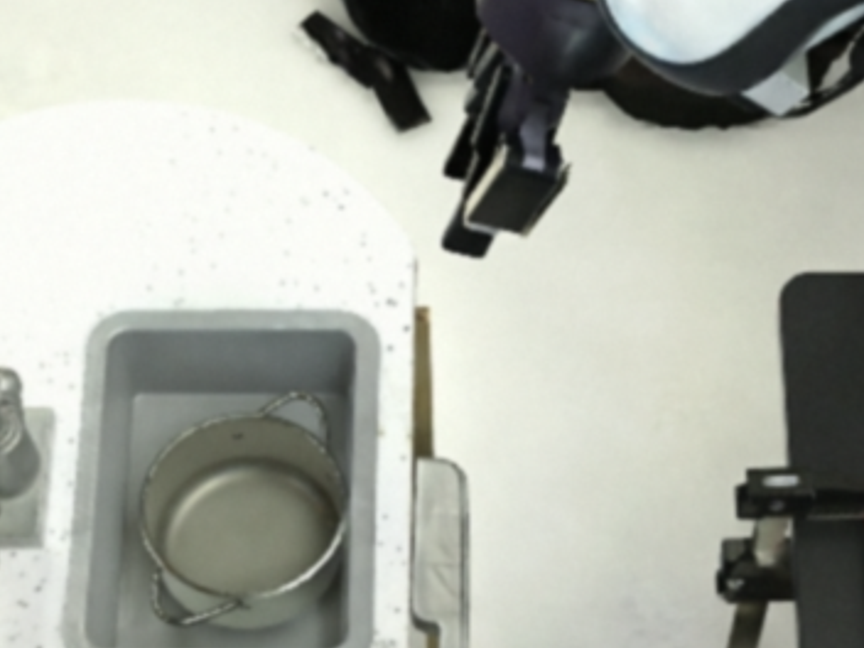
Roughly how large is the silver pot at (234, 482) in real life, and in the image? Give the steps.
Real size ~ 13.5 cm
Opposite edges: (230, 415), (262, 628)
Apparent size = sqrt((262 - 230)**2 + (628 - 415)**2) = 215 px
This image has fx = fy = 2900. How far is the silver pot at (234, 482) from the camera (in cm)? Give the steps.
Distance = focal length * real size / apparent size = 2900 * 13.5 / 215 = 182.1 cm
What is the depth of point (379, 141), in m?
2.603
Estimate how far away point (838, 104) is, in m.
2.585
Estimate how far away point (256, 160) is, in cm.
191.1
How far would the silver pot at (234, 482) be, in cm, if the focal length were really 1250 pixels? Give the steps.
Distance = focal length * real size / apparent size = 1250 * 13.5 / 215 = 78.5 cm
